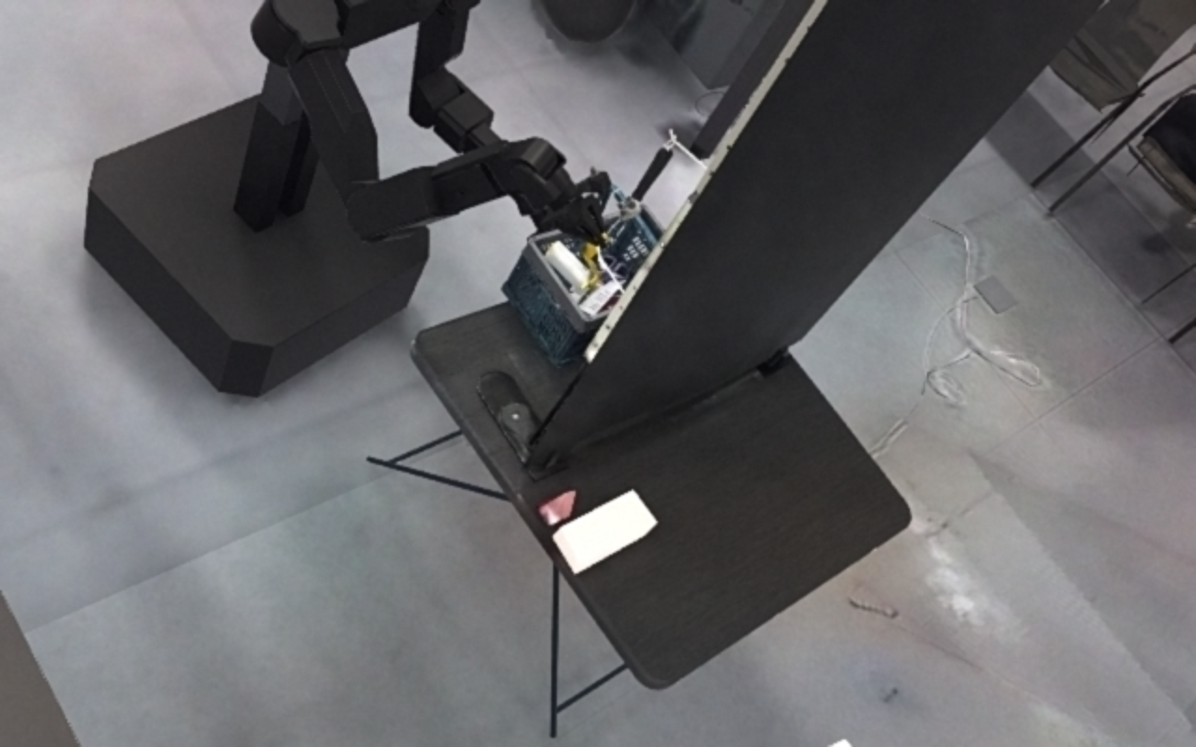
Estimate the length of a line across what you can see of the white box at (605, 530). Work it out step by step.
Real size: about 7.8 cm
Endpoints: (594, 510), (616, 550)
Size in pixels = sqrt((616 - 594)^2 + (550 - 510)^2) = 46 px
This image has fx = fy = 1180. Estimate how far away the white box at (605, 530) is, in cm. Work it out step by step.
Distance from the camera = focal length * real size / size in pixels = 1180 * 7.8 / 46 = 200.1 cm
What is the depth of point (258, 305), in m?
2.595
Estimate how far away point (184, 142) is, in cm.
276.2
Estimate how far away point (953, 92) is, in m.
1.684
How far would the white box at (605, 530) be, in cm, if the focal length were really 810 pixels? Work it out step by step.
Distance from the camera = focal length * real size / size in pixels = 810 * 7.8 / 46 = 137.3 cm
